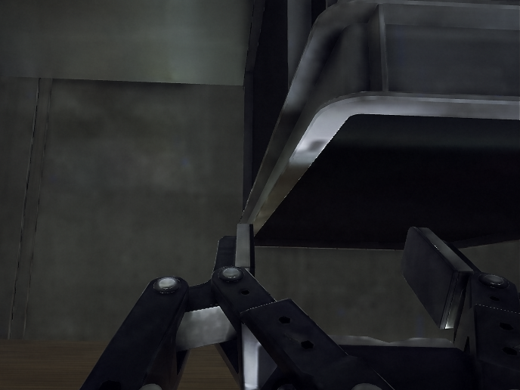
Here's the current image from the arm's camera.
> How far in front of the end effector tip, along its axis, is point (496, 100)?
0.5 inches
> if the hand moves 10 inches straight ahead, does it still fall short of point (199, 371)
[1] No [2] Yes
1
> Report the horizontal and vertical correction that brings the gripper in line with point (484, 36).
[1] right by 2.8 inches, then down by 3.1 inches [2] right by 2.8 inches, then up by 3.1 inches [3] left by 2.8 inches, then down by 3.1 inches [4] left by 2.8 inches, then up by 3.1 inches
2
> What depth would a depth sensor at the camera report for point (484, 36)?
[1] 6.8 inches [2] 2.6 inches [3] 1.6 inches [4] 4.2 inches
1
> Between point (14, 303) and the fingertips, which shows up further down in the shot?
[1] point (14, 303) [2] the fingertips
1
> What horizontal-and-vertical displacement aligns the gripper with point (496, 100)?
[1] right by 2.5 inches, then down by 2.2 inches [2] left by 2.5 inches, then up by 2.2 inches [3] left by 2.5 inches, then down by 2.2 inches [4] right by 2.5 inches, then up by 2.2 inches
4
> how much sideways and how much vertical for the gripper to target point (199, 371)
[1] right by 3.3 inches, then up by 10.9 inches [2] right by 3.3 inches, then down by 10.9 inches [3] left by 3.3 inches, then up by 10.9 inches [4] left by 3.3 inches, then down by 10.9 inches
4
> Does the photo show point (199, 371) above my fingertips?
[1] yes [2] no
2
